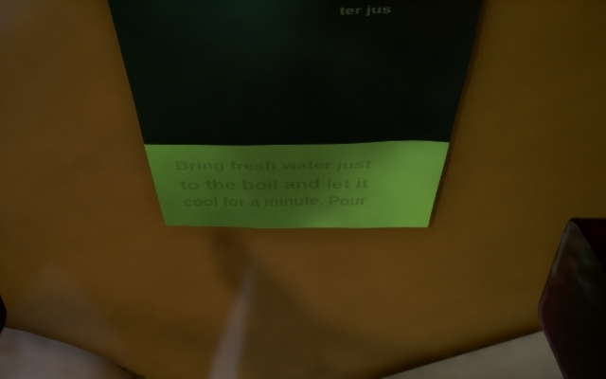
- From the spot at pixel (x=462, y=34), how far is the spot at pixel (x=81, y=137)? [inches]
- 3.4 in
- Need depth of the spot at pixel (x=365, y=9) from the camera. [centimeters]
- 10.1 cm
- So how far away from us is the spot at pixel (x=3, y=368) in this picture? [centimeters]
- 17.0 cm
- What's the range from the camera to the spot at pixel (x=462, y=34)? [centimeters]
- 10.5 cm
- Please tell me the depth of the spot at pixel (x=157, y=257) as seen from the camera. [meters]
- 0.160 m
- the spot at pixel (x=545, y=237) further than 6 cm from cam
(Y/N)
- Y
